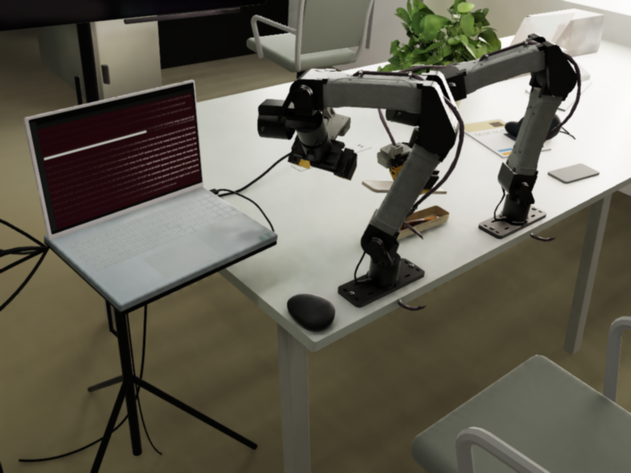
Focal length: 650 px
Compute the depth of the potted plant at pixel (427, 22) in camera coordinates. Report lengths in centimetres. Roughly is fine. Answer: 212 centimetres
What is the depth value of the laptop stand at pixel (136, 441)? Report lengths in centimetres. Roughly is fine. Answer: 178 centimetres
Tell me the distance from the viewpoint to the grey rectangular slab at pixel (570, 175). Report lengths in centimetres. Roughly is fine. Answer: 186 centimetres
how far is the black computer mouse at pixel (312, 315) from the grey rectangular slab at pixel (570, 175) in real life
Report lengths in centimetres. Roughly is fine. Answer: 103 centimetres
Distance of the black computer mouse at pixel (312, 315) from the lens? Report lengths in centimetres. Roughly is fine. Answer: 122 centimetres
how far apart the laptop stand at pixel (136, 441) and the potted plant at pixel (427, 22)
Report lengths in centimetres. Roughly is fine. Answer: 157 centimetres
Tell me which of the surface at (371, 241) and the surface at (431, 45) sits nearer to the lens. Answer: The surface at (371, 241)
